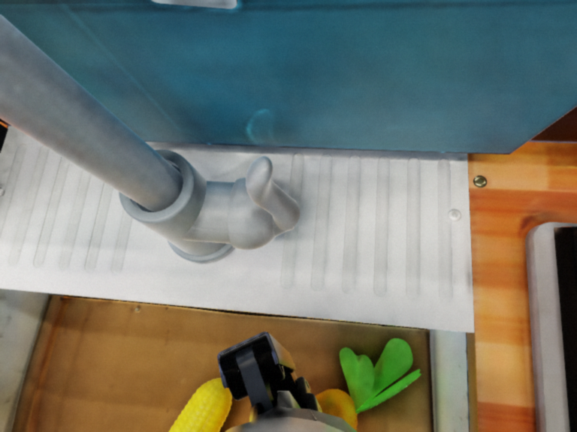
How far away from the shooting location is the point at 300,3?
10.2 centimetres

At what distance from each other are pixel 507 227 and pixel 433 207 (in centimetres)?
4.2

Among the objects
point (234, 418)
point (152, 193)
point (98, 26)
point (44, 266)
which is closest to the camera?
point (98, 26)

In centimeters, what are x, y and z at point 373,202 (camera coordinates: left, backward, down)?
(-5.2, -23.9, -0.9)

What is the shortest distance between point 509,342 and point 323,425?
14.8cm

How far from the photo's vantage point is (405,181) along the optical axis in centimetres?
24.0

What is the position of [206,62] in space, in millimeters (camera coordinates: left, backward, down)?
(28, -132, -52)

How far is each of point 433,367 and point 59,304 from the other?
0.314 metres

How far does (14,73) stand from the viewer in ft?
0.281

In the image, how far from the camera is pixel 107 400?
31.2cm

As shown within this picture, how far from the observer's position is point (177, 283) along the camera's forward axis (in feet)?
0.783

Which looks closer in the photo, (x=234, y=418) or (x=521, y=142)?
(x=521, y=142)

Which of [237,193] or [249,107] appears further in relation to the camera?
[237,193]

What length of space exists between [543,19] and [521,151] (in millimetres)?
156

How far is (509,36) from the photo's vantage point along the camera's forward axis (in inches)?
4.24

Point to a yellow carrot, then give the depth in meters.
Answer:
[372, 382], 0.270 meters

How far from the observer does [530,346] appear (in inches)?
8.14

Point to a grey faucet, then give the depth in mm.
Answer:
(104, 149), 121 mm

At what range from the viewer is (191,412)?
0.901ft
